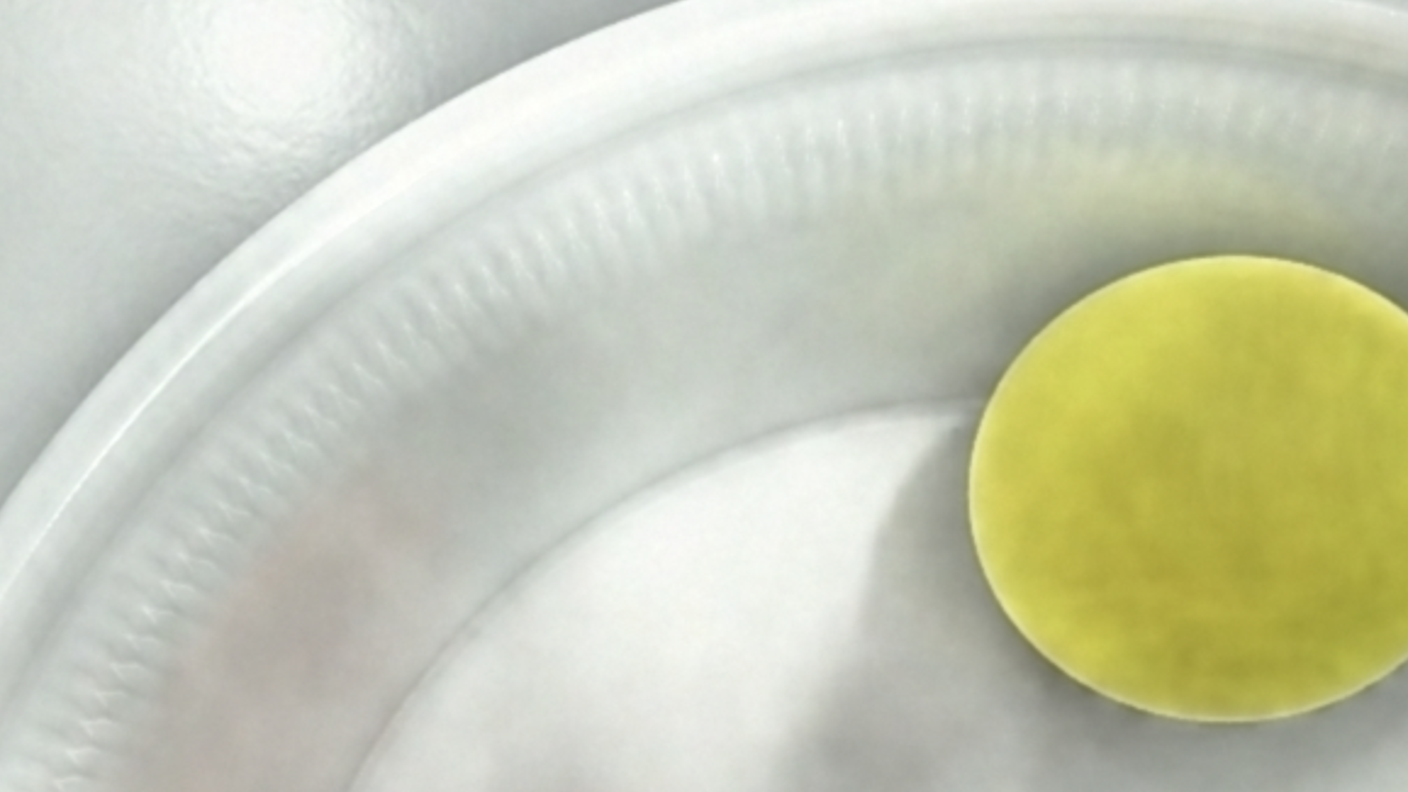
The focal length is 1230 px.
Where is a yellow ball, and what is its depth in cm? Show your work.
Location: (1231, 459)
Endpoints: (1231, 255), (1231, 721)
Size in pixels = 721 − 255 = 466 px
Actual size ≈ 3.7 cm
Depth = focal length × actual size ÷ size in pixels = 1230 × 3.7 ÷ 466 = 9.8 cm
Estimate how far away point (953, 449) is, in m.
0.13
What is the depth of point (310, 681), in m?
0.12
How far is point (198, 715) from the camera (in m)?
0.11
